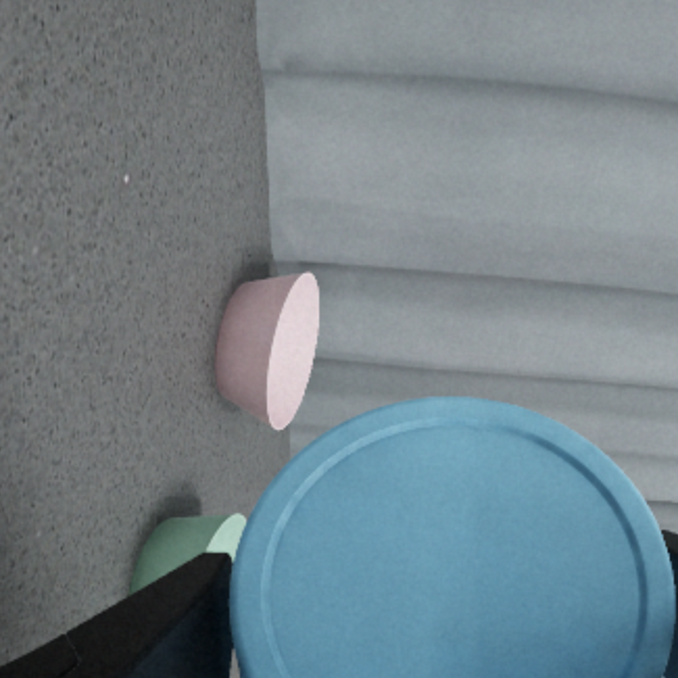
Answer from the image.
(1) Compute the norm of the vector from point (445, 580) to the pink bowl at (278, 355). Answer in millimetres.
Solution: 498 mm
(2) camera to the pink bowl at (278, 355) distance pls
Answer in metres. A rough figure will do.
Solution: 0.58 m
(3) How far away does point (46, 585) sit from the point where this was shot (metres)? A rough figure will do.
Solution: 0.33 m
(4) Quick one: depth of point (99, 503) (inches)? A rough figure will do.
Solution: 15 in
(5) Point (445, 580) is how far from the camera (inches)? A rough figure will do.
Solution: 3 in
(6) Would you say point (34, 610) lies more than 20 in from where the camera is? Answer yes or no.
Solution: no
